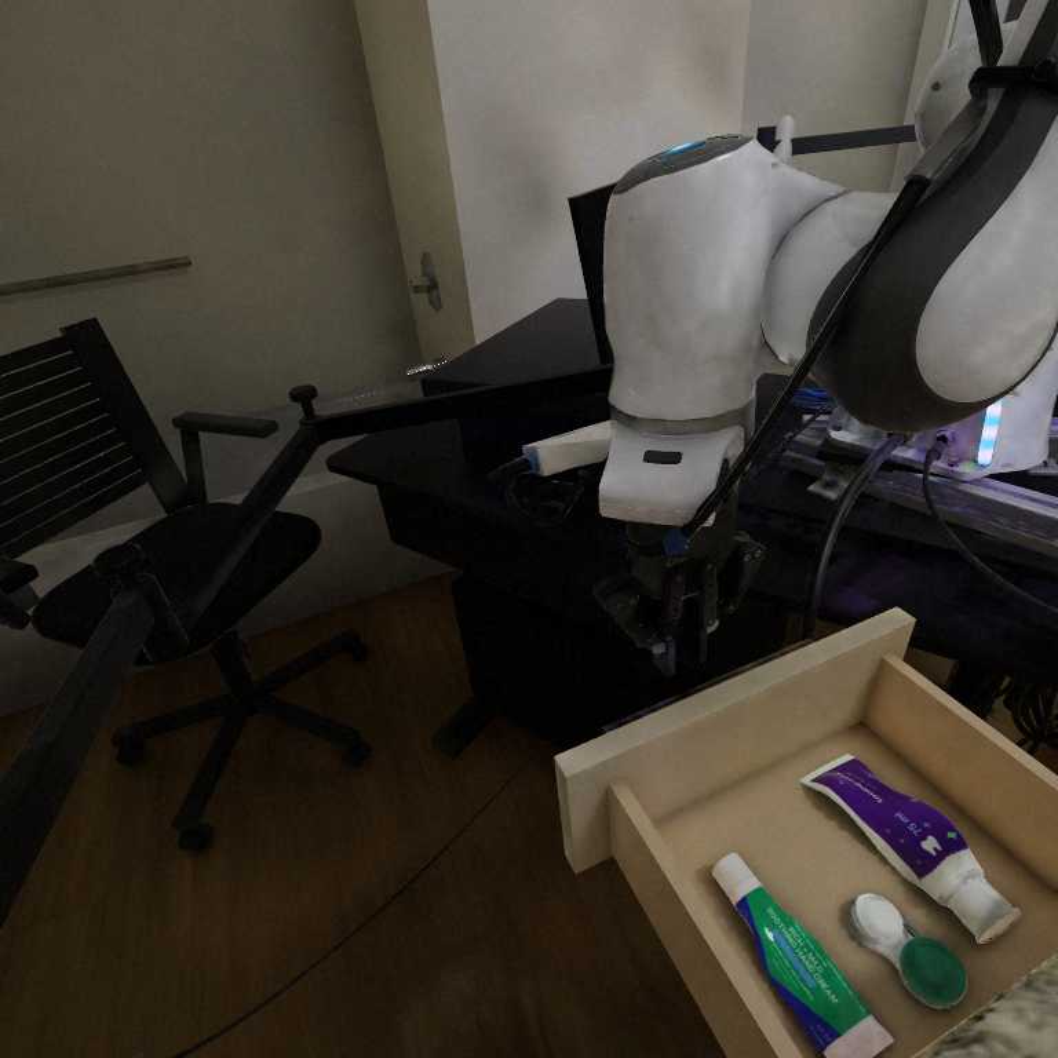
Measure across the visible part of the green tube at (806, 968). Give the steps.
True size ~ 3.5 cm
Endpoints: (779, 991), (826, 954)
Size in pixels = sqrt((826 - 779)**2 + (991 - 954)**2) = 60 px
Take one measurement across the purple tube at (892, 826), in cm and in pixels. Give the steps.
True size ~ 4.4 cm
Endpoints: (875, 845), (918, 799)
Size in pixels = sqrt((918 - 875)**2 + (845 - 799)**2) = 63 px
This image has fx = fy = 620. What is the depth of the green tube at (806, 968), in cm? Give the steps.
Distance from the camera = focal length * true size / size in pixels = 620 * 3.5 / 60 = 36.2 cm
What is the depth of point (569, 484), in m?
0.391
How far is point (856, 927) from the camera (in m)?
0.386
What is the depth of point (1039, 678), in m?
0.512
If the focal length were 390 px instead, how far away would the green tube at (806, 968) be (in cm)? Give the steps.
Distance from the camera = focal length * true size / size in pixels = 390 * 3.5 / 60 = 22.8 cm
